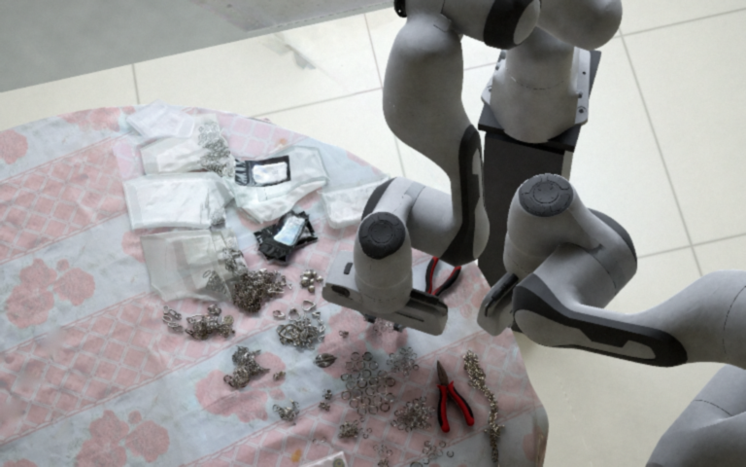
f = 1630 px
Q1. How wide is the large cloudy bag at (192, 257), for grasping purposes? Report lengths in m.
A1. 0.12 meters

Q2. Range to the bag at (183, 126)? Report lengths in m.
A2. 2.81 meters

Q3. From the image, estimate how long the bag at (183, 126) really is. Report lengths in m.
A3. 0.12 meters

